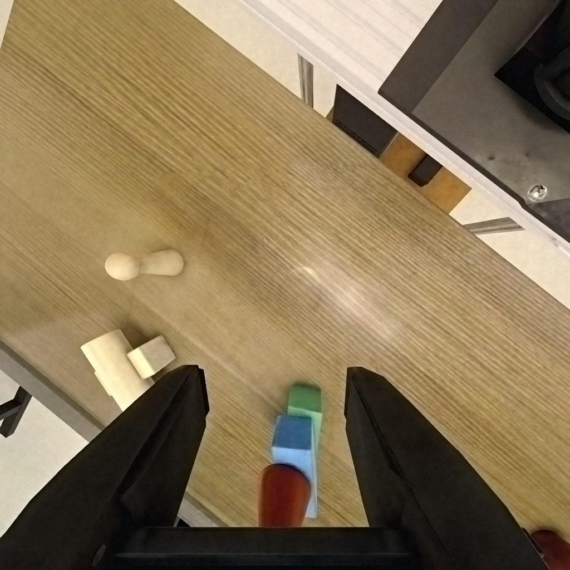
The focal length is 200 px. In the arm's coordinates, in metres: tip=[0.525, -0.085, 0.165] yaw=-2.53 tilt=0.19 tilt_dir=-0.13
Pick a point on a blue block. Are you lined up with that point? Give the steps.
Blue block: at (297, 448)
Spot straight below the gripper: (298, 308)
Error right in the picture ≈ 0.004 m
Error up in the picture ≈ -0.085 m
Picture right, in the arm's axes = (cos(yaw), sin(yaw)) = (cos(-2.53), sin(-2.53)) = (-0.819, -0.574)
Picture up, in the arm's axes = (-sin(yaw), cos(yaw)) = (0.574, -0.819)
Move = error right × picture right + error up × picture up = 0.004 × (-0.819, -0.574) + (-0.085) × (0.574, -0.819) = (-0.052, 0.067) m
New position = tip + move = (0.525, -0.085) + (-0.052, 0.067) = (0.473, -0.018) m
Length of the move = √((-0.052)² + 0.067²) = 0.085 m
Lined up (within 0.02 m)? 0.085 ≥ 0.02, so no
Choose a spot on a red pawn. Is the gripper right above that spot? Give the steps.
Red pawn: at (290, 507)
Spot straight below the gripper: (298, 308)
Error right in the picture ≈ 0.003 m
Error up in the picture ≈ -0.104 m
Picture right, in the arm's axes = (cos(yaw), sin(yaw)) = (cos(-2.53), sin(-2.53)) = (-0.819, -0.574)
Picture up, in the arm's axes = (-sin(yaw), cos(yaw)) = (0.574, -0.819)
Move = error right × picture right + error up × picture up = 0.003 × (-0.819, -0.574) + (-0.104) × (0.574, -0.819) = (-0.062, 0.083) m
New position = tip + move = (0.525, -0.085) + (-0.062, 0.083) = (0.463, -0.002) m
Length of the move = √((-0.062)² + 0.083²) = 0.104 m
Lined up (within 0.02 m)? 0.104 ≥ 0.02, so no
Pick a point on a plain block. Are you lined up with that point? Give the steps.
Plain block: at (153, 358)
Spot straight below the gripper: (298, 308)
Error right in the picture ≈ -0.135 m
Error up in the picture ≈ -0.047 m
Picture right, in the arm's axes = (cos(yaw), sin(yaw)) = (cos(-2.53), sin(-2.53)) = (-0.819, -0.574)
Picture up, in the arm's axes = (-sin(yaw), cos(yaw)) = (0.574, -0.819)
Move = error right × picture right + error up × picture up = -0.135 × (-0.819, -0.574) + (-0.047) × (0.574, -0.819) = (0.084, 0.116) m
New position = tip + move = (0.525, -0.085) + (0.084, 0.116) = (0.609, 0.031) m
Length of the move = √(0.084² + 0.116²) = 0.143 m
Lined up (within 0.02 m)? 0.143 ≥ 0.02, so no
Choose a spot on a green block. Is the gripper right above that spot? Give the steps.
Green block: at (309, 398)
Spot straight below the gripper: (298, 308)
Error right in the picture ≈ 0.012 m
Error up in the picture ≈ -0.079 m
Picture right, in the arm's axes = (cos(yaw), sin(yaw)) = (cos(-2.53), sin(-2.53)) = (-0.819, -0.574)
Picture up, in the arm's axes = (-sin(yaw), cos(yaw)) = (0.574, -0.819)
Move = error right × picture right + error up × picture up = 0.012 × (-0.819, -0.574) + (-0.079) × (0.574, -0.819) = (-0.055, 0.058) m
New position = tip + move = (0.525, -0.085) + (-0.055, 0.058) = (0.470, -0.027) m
Length of the move = √((-0.055)² + 0.058²) = 0.080 m
Lined up (within 0.02 m)? 0.080 ≥ 0.02, so no
